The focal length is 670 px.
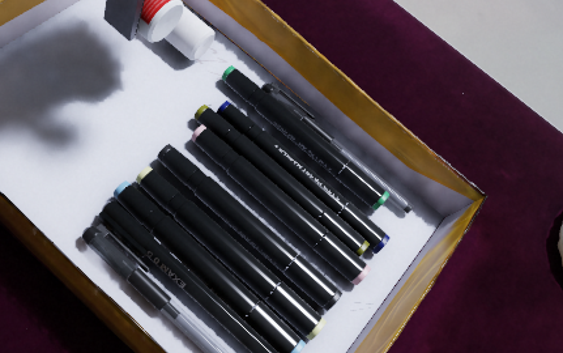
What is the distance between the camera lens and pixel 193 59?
49.1 centimetres

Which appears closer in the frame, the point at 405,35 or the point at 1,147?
the point at 1,147

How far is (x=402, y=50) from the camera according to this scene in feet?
1.924

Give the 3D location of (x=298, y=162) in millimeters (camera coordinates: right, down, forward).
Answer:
(12, -10, 467)

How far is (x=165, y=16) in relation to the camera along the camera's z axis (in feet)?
1.361

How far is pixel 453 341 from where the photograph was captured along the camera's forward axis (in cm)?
45.9

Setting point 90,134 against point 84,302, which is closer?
point 84,302

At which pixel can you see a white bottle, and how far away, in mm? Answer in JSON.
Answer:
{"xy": [150, 24], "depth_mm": 411}

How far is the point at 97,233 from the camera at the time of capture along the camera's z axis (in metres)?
0.396

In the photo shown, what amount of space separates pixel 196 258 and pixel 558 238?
299 mm

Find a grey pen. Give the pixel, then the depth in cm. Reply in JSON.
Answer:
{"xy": [393, 196], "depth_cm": 48.8}

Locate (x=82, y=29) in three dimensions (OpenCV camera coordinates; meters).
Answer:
(-0.145, -0.107, 0.481)

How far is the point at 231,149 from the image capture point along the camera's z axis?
17.94 inches

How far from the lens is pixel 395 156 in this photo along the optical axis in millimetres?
499

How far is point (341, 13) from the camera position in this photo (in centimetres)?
58.4

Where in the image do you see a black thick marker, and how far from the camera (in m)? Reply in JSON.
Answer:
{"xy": [225, 211], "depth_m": 0.431}

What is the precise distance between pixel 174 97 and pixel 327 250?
15.4 cm

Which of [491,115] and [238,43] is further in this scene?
[491,115]

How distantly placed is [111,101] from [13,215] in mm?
123

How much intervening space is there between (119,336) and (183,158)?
0.120 meters
